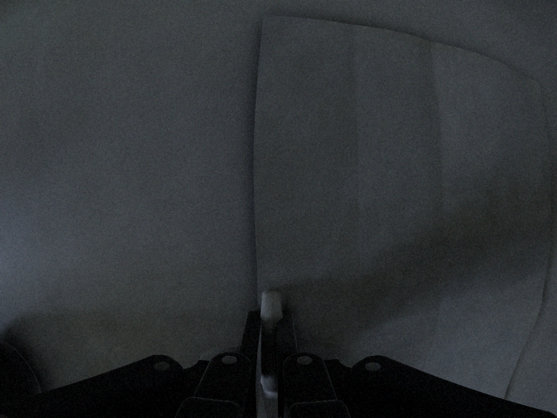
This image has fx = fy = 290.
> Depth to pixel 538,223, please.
Approximately 12.5 cm
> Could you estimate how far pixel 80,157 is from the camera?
Approximately 12.9 cm
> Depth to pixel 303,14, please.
Approximately 12.3 cm
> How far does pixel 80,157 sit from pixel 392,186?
Approximately 16.1 cm
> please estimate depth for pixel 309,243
Approximately 11.8 cm
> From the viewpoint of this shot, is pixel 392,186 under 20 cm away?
Yes
